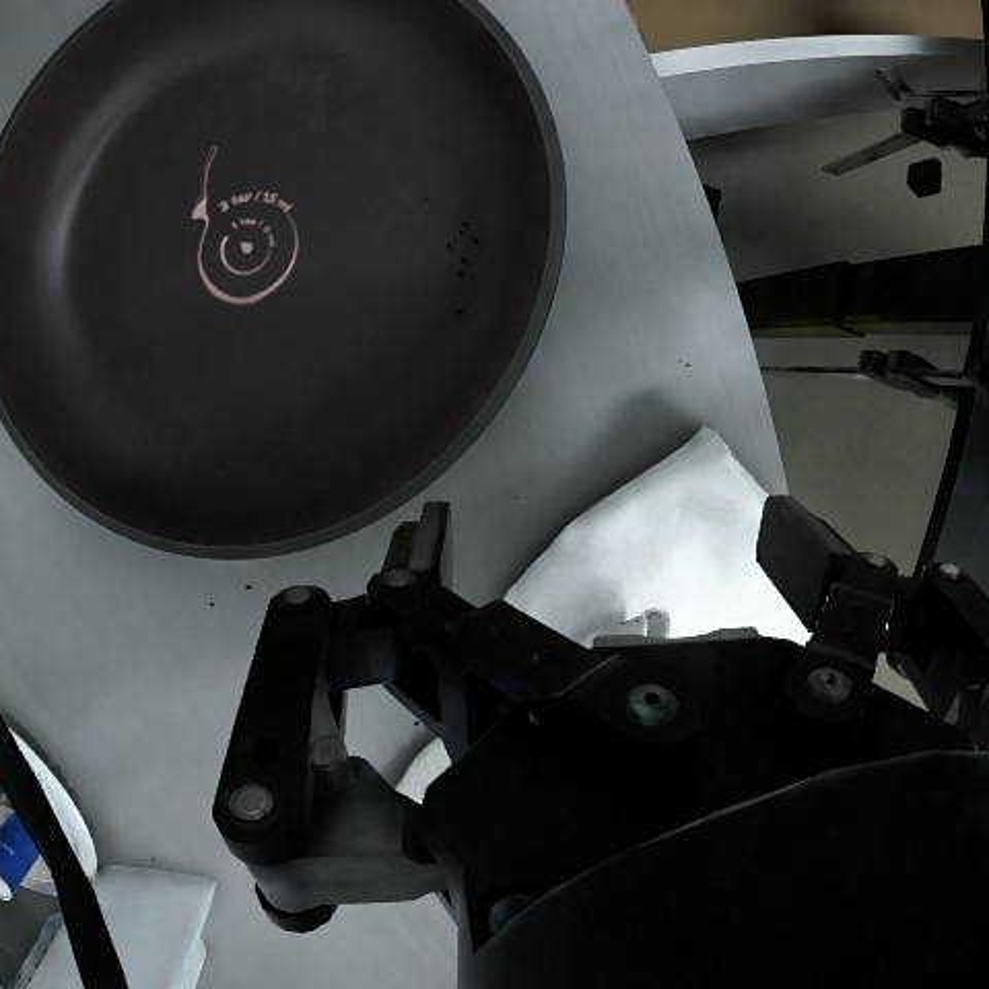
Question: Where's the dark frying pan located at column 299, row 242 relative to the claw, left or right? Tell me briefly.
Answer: Going by the photo, left.

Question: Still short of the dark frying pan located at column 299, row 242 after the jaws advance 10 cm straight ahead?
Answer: Yes.

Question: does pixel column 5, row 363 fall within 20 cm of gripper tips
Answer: No.

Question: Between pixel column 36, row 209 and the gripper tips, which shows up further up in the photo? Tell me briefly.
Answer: Pixel column 36, row 209 is further up in the photo.

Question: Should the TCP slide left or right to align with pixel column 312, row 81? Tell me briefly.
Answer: Left, judging by the image.

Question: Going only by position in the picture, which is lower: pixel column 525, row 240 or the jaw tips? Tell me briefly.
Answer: In the picture, the jaw tips appear lower than pixel column 525, row 240.

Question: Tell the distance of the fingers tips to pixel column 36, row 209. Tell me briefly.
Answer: I'd put it at 34.6 cm.

